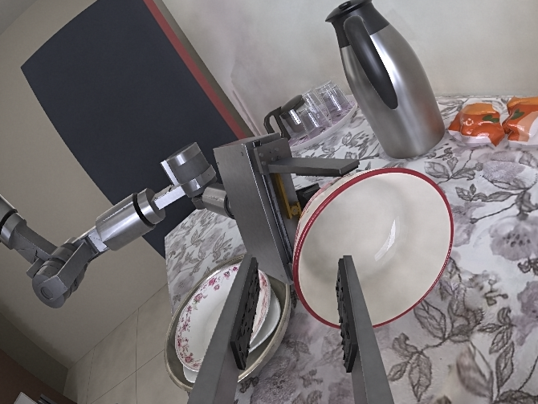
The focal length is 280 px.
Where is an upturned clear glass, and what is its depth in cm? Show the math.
Position in the image: (305, 112)
Endpoints: (301, 125), (323, 112)
Span in pixels = sqrt((323 - 301)^2 + (125 - 112)^2) = 26 px
Physical span ≈ 6.8 cm
Depth = focal length * physical span / span in pixels = 280 * 6.8 / 26 = 73.2 cm
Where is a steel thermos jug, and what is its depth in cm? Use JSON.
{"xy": [413, 112], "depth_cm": 40.5}
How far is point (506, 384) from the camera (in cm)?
12.9
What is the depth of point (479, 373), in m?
0.151
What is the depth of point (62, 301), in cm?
27.7
